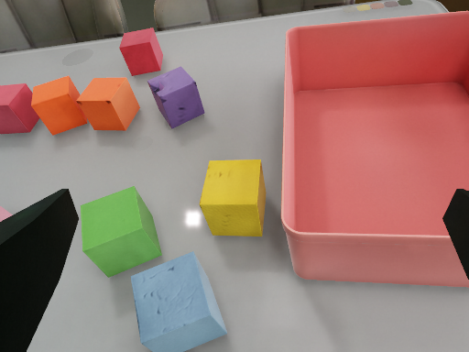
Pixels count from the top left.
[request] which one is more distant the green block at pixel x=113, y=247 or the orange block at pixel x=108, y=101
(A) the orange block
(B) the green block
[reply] (A) the orange block
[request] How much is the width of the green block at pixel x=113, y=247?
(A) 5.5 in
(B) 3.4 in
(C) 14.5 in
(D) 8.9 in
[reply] (B) 3.4 in
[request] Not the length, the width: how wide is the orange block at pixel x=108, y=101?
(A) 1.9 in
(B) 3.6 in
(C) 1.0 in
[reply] (B) 3.6 in
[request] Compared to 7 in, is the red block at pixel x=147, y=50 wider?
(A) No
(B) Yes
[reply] (A) No
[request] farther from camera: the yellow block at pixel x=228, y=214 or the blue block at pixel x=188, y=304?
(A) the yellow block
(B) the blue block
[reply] (A) the yellow block
